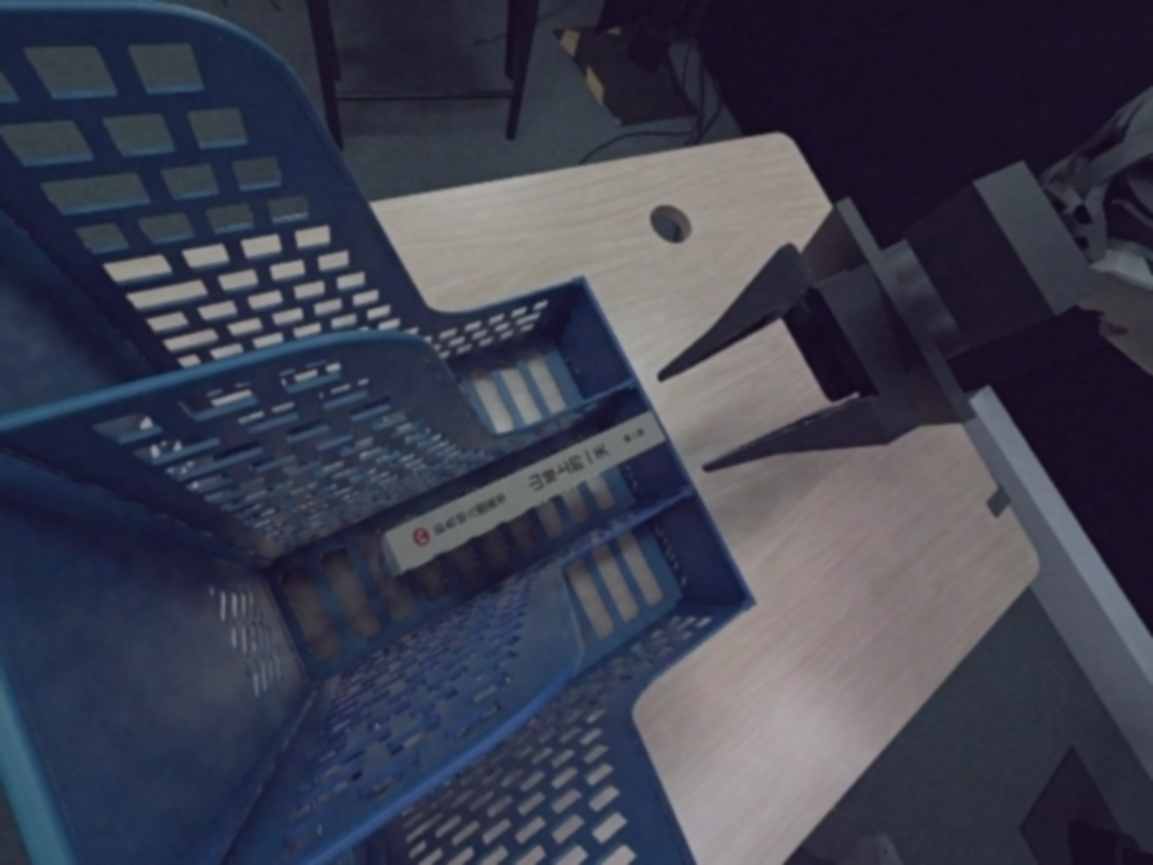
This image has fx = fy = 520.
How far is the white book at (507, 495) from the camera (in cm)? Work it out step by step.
Real size ≈ 13.5 cm
Edge pixels: (378, 560), (656, 421)
Size in the image = √((656 − 378)² + (560 − 421)²) = 311 px
Depth = focal length × real size / size in the image = 520 × 13.5 / 311 = 22.6 cm
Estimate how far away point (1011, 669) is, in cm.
141.7
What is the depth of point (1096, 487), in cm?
142.0
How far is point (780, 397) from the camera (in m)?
0.523
